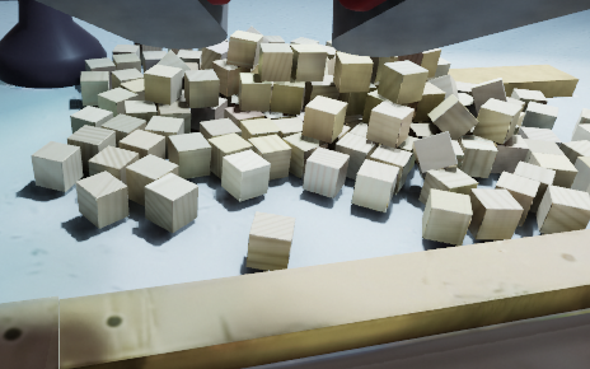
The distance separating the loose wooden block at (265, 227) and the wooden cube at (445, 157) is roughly 6.2 centimetres.
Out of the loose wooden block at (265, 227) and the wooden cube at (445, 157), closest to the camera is the loose wooden block.
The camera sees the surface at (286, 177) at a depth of 17.1 centimetres.
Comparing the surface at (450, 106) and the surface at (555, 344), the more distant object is the surface at (450, 106).
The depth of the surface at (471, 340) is 12.1 centimetres.
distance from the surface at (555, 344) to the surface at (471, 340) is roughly 1.8 centimetres
